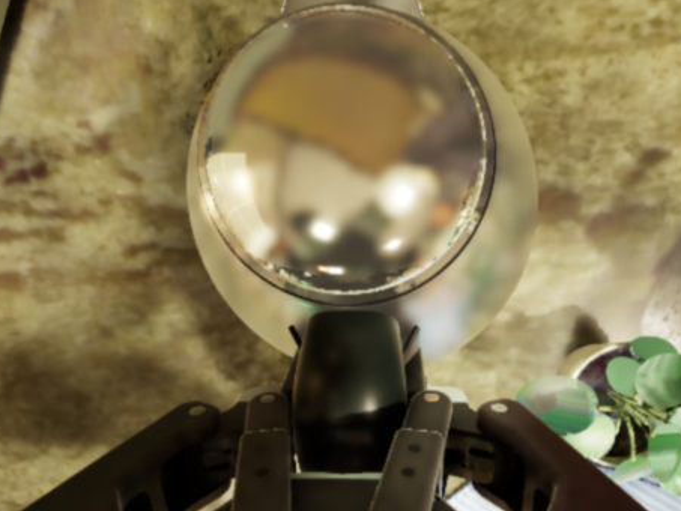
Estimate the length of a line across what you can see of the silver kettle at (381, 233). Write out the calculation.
True size ≈ 12.5 cm
Edge pixels: (279, 14), (440, 359)
Size in the image = √((440 - 279)² + (359 - 14)²) = 381 px
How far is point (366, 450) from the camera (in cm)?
15.1
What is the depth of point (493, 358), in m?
0.416
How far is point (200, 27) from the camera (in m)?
0.399
